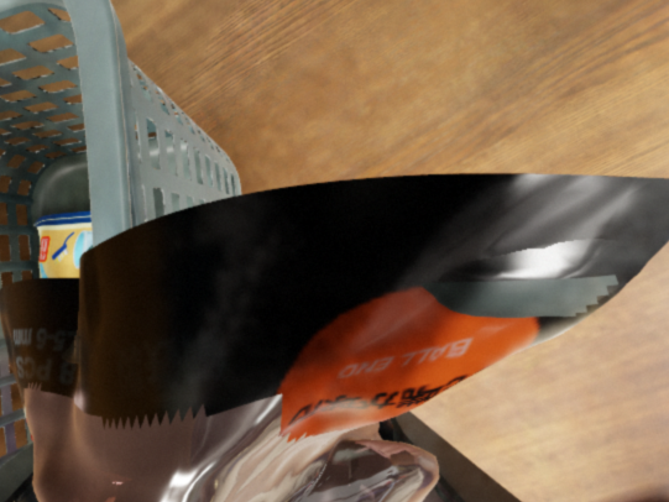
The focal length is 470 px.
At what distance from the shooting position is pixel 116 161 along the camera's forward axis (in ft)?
0.525

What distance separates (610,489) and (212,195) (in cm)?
38.7

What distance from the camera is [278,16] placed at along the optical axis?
434mm

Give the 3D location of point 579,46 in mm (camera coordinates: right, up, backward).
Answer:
(181, 159, -407)

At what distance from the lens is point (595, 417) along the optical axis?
0.414 metres

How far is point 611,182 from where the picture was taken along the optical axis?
0.091ft

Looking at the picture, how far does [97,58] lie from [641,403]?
0.445m

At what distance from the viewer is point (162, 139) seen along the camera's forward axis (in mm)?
242

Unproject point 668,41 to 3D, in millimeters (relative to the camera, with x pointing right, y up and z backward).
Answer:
(238, 155, -400)

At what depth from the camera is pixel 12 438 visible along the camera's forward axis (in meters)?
0.391

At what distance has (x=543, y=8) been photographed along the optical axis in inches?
16.09

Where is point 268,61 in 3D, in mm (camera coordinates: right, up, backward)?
(-67, 179, -436)

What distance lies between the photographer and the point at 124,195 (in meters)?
0.161

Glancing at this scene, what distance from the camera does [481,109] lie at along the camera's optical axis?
0.416 metres

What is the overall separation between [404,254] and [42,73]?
58.5 cm
